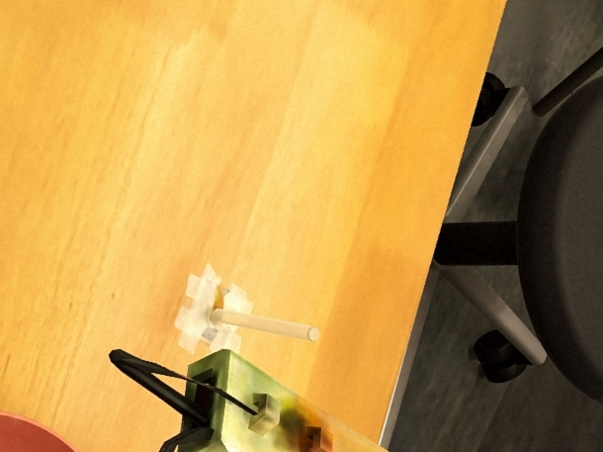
nearer of the whitish rod at (277,323) and the spot at (563,109):
the whitish rod at (277,323)
estimated depth of the spot at (295,53):
90.8 centimetres
depth to the spot at (509,420):
214.1 centimetres
distance camera to the spot at (565,121):
152.3 centimetres
depth at the spot at (116,445):
81.9 centimetres
